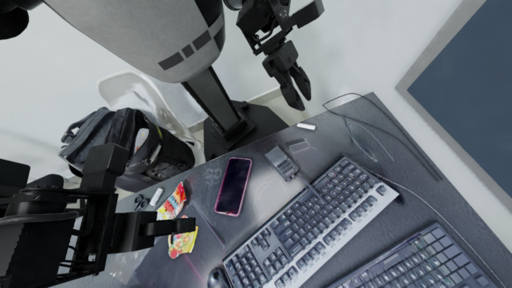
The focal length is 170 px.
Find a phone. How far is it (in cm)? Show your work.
Position in the image: (237, 173)
Edges: (226, 214), (240, 158)
Apparent span = sqrt((240 - 226)**2 + (214 - 158)**2) = 58 px
True span ~ 17.7 cm
Depth = focal length * true span / apparent span = 170 * 17.7 / 58 = 51.9 cm
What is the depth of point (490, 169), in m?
0.344
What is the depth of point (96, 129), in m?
0.749
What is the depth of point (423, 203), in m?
0.448
